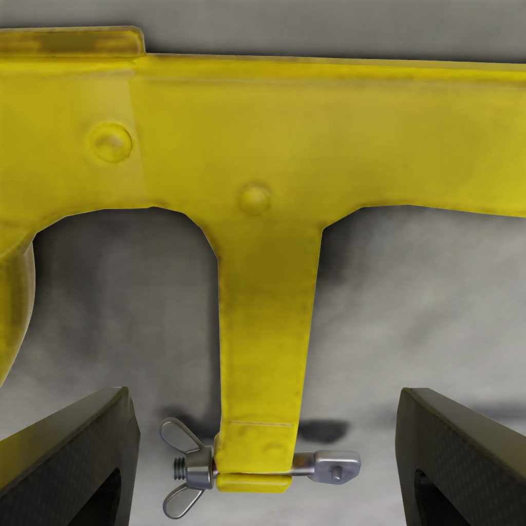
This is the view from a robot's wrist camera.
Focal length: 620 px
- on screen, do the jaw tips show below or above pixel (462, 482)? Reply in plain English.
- In the photo, the jaw tips are above pixel (462, 482).
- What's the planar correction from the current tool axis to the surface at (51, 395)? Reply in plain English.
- The in-plane displacement from the gripper axis to the surface at (51, 395) amounts to 5.5 centimeters to the left and 2.6 centimeters down.
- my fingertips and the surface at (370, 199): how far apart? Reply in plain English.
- roughly 4.2 centimeters
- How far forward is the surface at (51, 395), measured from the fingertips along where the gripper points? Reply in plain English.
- 4.6 centimeters along the approach axis.
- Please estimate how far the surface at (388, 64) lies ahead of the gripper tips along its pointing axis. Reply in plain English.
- Something like 1.0 centimeters.
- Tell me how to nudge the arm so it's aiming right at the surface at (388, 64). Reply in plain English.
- Jog 1.9 centimeters to the right and 5.8 centimeters up.
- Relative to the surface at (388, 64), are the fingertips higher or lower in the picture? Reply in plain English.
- The fingertips are lower in the picture.
